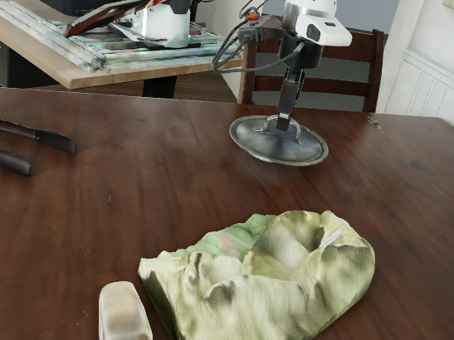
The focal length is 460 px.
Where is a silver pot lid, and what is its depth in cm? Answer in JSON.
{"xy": [254, 136], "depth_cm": 85.4}
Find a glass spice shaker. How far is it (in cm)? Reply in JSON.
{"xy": [114, 301], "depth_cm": 44.9}
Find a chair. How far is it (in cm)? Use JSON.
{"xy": [360, 44], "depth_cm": 126.4}
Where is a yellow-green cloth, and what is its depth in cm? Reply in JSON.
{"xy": [261, 299], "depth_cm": 49.1}
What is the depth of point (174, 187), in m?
0.717
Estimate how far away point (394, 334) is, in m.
0.544
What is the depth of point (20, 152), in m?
0.708
